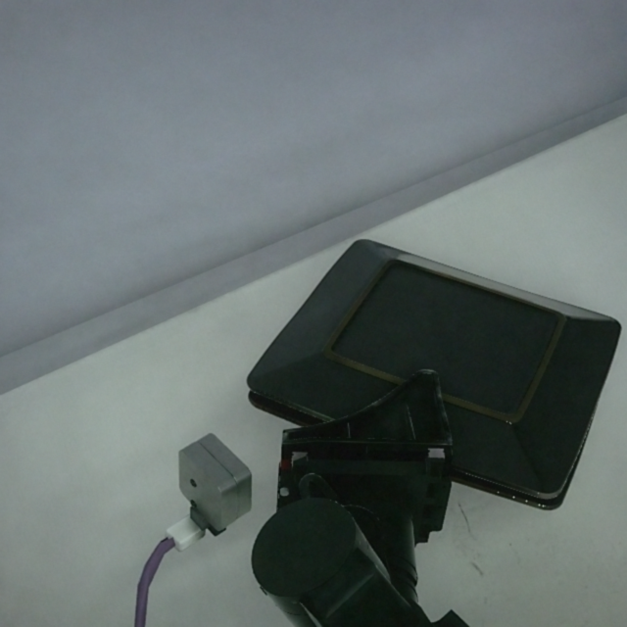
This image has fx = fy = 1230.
front-most of the square plate at column 335, row 353, the spot at pixel column 116, row 265 ... the square plate at column 335, row 353
camera-to-spot at pixel column 618, row 583 distance ... 35.0 inches
the spot at pixel column 198, row 300 range from camera ... 39.7 inches
the spot at pixel column 42, row 312 camera depth ... 38.0 inches
camera-to-spot at pixel column 144, row 242 distance ... 36.8 inches
sensor-to-spot at pixel column 605, row 338 distance ... 34.6 inches
camera range to the spot at pixel column 102, row 220 ... 34.8 inches
